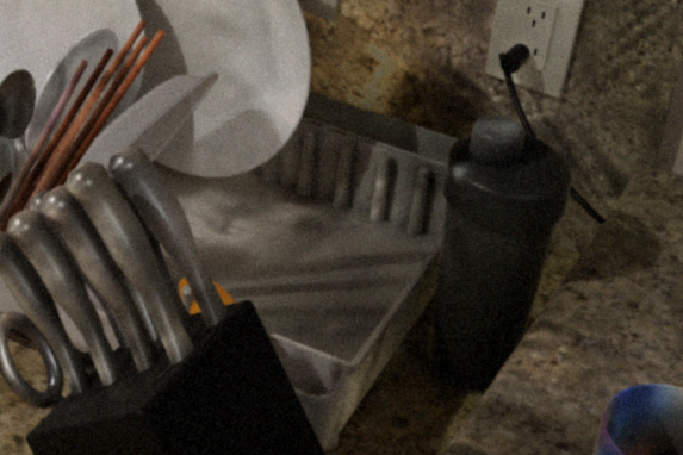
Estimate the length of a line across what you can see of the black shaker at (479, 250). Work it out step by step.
Real size ≈ 8.2 cm
Edges: (441, 242), (544, 266)
Size in pixels = √((544 - 441)² + (266 - 242)²) = 106 px
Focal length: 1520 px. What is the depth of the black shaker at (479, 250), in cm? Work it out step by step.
Depth = focal length × real size / size in pixels = 1520 × 8.2 / 106 = 117.6 cm
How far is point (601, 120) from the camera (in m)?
1.35
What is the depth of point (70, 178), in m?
0.90
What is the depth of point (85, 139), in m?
1.13
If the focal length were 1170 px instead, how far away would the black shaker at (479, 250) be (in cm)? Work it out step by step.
Depth = focal length × real size / size in pixels = 1170 × 8.2 / 106 = 90.5 cm
